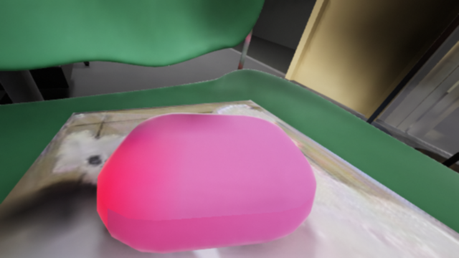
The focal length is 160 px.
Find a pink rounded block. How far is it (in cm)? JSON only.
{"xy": [143, 201], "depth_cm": 5.1}
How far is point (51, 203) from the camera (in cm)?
8.0
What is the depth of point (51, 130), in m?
0.148
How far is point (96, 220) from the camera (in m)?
0.075
